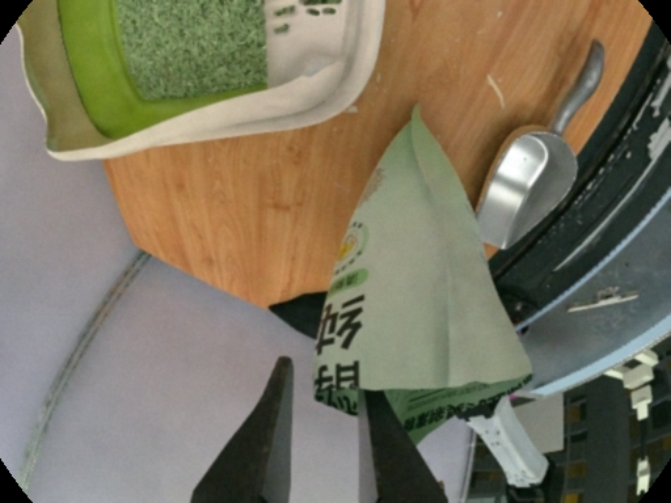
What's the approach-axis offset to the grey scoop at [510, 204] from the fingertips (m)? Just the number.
0.153
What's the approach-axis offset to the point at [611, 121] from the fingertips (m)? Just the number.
0.102
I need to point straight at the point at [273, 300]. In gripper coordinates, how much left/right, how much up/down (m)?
left: 0.126, down: 0.226
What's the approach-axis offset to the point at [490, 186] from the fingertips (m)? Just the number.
0.159
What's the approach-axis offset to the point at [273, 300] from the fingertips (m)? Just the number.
0.367
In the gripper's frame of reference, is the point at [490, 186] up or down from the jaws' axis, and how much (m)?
up: 0.063
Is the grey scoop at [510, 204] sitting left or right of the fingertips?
right
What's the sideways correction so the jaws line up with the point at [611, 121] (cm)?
right: 28.2
